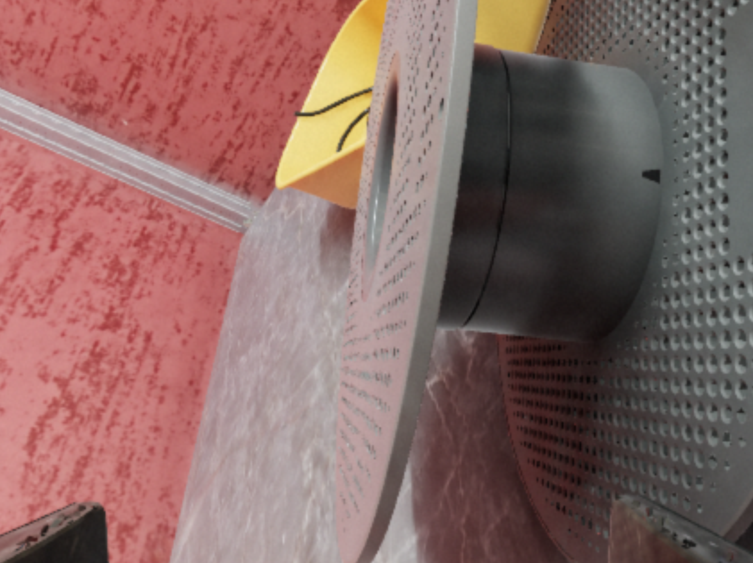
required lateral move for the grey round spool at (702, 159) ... right
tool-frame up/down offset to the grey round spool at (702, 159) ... 4 centimeters up
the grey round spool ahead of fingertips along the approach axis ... 7 centimeters
